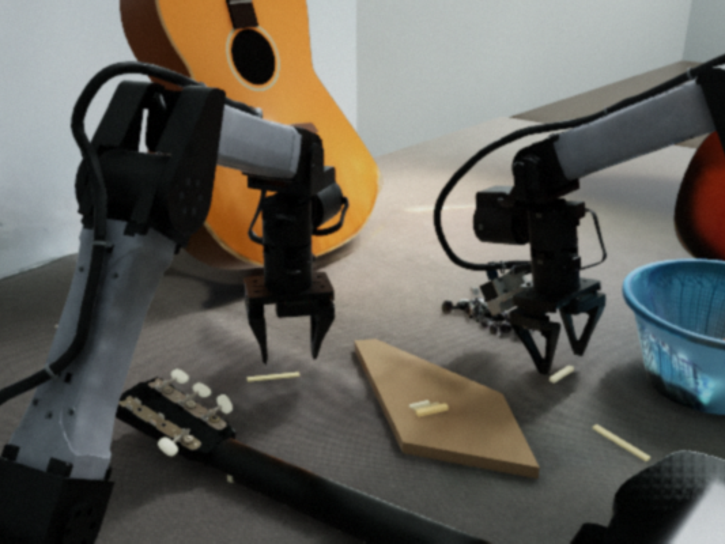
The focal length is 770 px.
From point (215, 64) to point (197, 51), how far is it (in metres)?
0.034

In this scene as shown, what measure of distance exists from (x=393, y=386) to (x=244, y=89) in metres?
0.539

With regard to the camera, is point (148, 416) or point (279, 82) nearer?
point (148, 416)

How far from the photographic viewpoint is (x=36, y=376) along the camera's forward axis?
558mm

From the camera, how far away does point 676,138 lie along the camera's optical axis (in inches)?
31.00

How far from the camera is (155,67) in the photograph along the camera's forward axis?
2.031 ft

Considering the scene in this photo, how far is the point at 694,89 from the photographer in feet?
2.474

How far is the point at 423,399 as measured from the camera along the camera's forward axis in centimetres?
92.3

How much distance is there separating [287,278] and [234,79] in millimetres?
438

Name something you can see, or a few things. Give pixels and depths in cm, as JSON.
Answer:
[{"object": "blue container", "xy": [679, 318], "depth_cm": 104.2}, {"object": "board", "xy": [480, 425], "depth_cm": 87.5}, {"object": "black guitar", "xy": [261, 473], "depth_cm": 77.7}]

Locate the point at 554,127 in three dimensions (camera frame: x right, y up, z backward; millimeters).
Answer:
(216, 163, -874)

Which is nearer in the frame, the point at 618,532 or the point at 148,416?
the point at 618,532

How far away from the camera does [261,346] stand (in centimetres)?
92.0

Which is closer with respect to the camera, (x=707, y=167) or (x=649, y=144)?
(x=649, y=144)

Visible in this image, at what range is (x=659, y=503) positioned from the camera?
2.092 feet

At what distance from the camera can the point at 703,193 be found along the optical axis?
1204mm

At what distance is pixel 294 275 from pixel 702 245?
67.6 cm

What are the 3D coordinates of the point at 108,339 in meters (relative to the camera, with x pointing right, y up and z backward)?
(-0.193, -0.051, -0.584)
